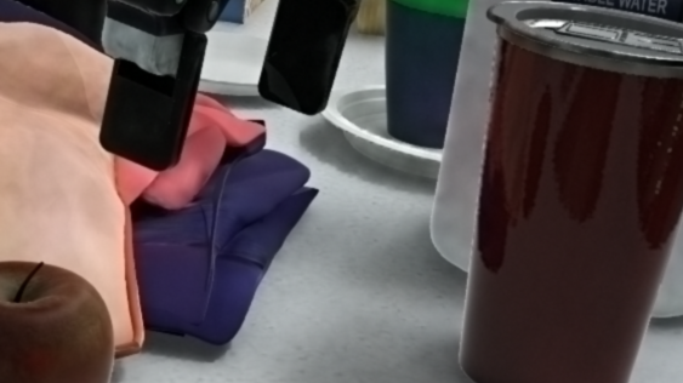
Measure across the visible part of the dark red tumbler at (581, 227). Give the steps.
True size ≈ 7.5 cm
Endpoints: (475, 209), (674, 243)
Size in pixels = sqrt((674 - 475)^2 + (243 - 209)^2) = 202 px
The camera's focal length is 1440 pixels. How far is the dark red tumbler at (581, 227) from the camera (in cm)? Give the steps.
Distance = focal length * true size / size in pixels = 1440 * 7.5 / 202 = 53.5 cm
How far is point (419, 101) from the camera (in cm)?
85.7
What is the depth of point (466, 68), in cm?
65.1
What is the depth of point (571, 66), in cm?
49.9
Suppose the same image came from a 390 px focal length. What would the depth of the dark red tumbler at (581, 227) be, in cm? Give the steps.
Distance = focal length * true size / size in pixels = 390 * 7.5 / 202 = 14.5 cm
